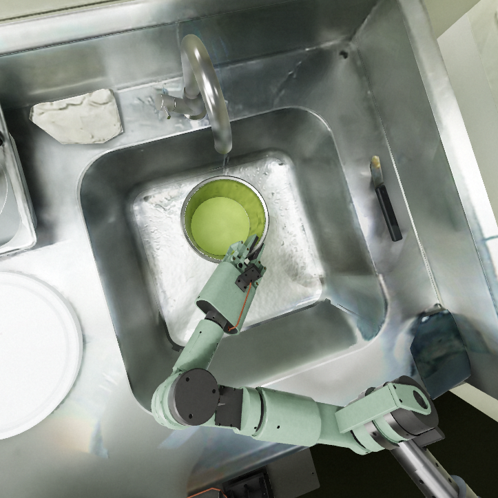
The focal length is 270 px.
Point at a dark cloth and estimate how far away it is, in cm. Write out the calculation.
Location: (429, 353)
Endpoints: (425, 316), (452, 387)
Apparent size = √((452 - 425)² + (387 - 316)²) = 76 px
True size ≈ 14.4 cm
Depth = focal length · true size / apparent size = 270 · 14.4 / 76 = 51.2 cm
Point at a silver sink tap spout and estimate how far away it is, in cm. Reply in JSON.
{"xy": [197, 66], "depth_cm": 32.0}
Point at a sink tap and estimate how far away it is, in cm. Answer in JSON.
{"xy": [192, 109], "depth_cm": 49.9}
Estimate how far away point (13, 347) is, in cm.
46.1
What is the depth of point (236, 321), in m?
0.472
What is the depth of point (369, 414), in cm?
38.7
